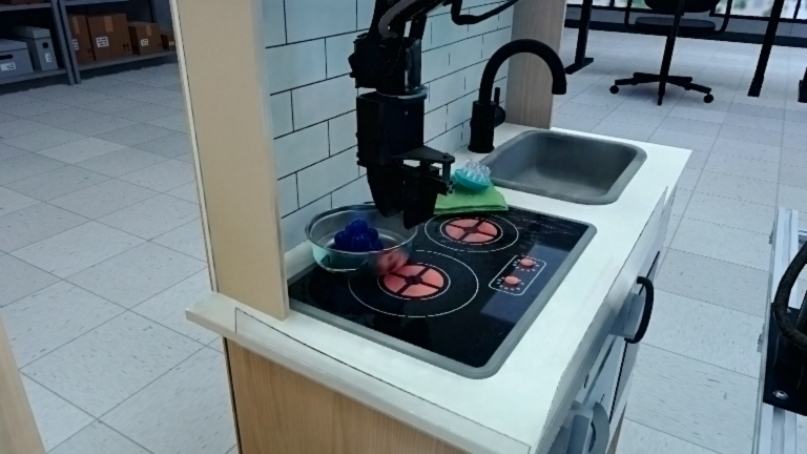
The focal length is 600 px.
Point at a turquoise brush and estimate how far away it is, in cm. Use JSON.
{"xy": [475, 178], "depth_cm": 65.6}
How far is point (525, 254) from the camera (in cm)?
54.7
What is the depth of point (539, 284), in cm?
50.1
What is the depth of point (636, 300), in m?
0.578
